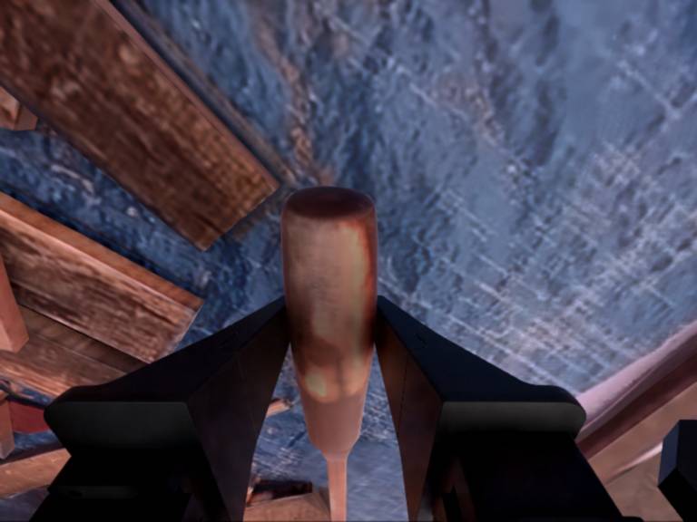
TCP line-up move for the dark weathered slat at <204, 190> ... left by 0.05 m and up by 0.04 m
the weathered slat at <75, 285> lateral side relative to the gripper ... left
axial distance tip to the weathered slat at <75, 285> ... 0.03 m
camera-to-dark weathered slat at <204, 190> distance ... 0.13 m
